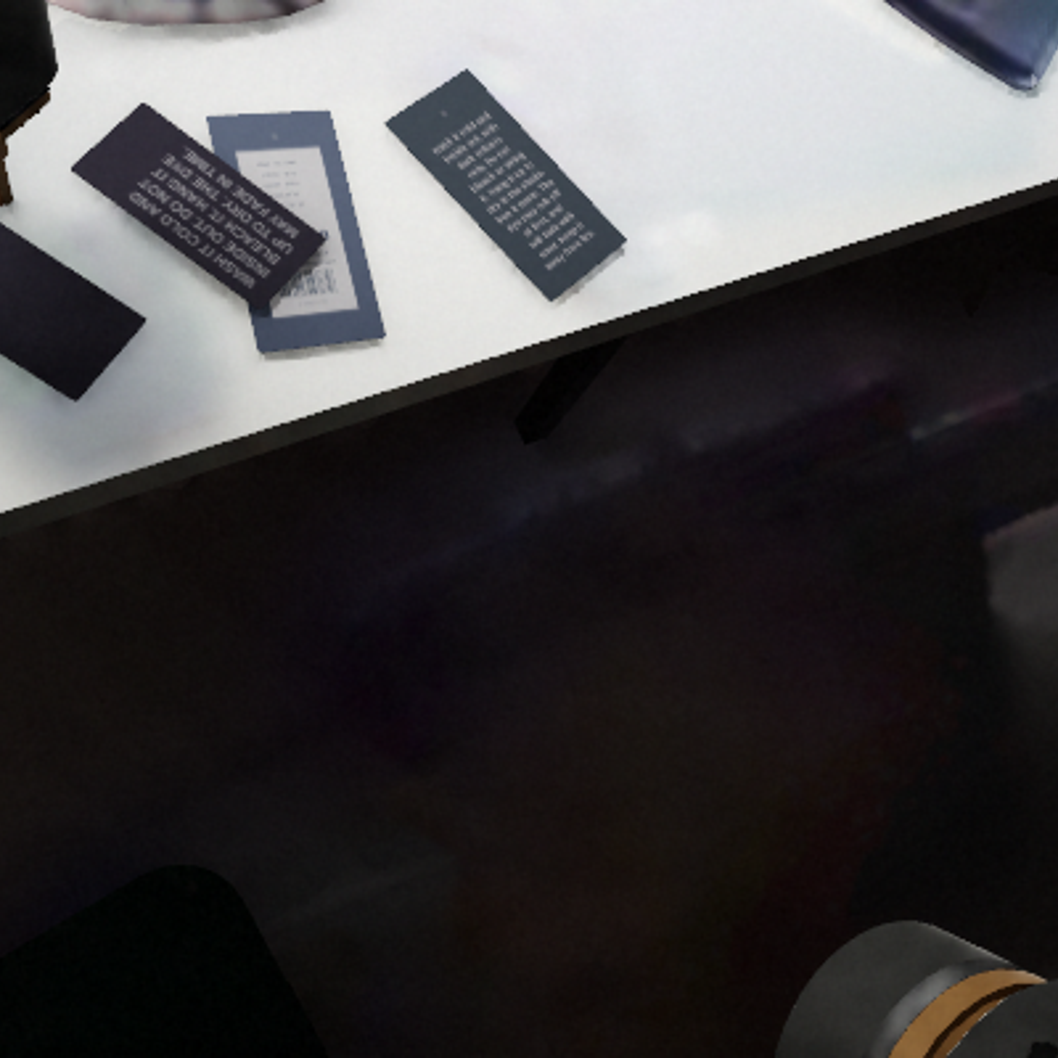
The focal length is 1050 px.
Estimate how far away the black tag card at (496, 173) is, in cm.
52.1
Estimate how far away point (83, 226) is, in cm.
45.8
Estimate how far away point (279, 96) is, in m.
0.502
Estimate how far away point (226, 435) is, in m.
0.451
